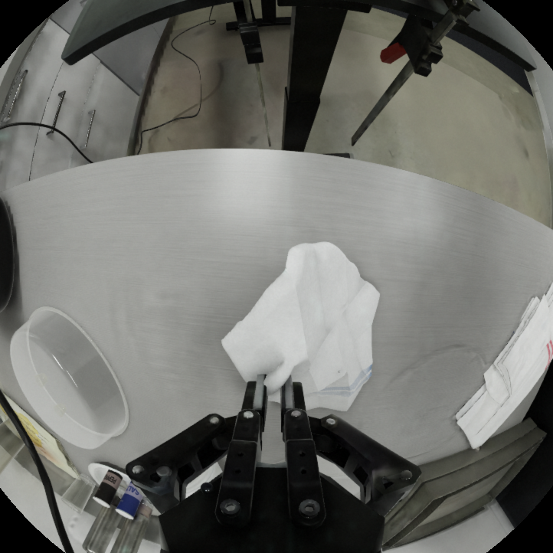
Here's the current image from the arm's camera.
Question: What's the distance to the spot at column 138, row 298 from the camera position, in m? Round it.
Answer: 0.24 meters

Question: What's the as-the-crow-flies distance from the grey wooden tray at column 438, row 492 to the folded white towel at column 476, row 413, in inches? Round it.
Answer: 6 inches

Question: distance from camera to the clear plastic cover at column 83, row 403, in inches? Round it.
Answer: 8 inches

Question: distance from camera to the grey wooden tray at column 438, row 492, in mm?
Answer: 227 millimeters

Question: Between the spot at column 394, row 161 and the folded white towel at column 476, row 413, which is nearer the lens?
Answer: the folded white towel at column 476, row 413

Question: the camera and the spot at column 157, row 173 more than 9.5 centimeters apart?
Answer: yes

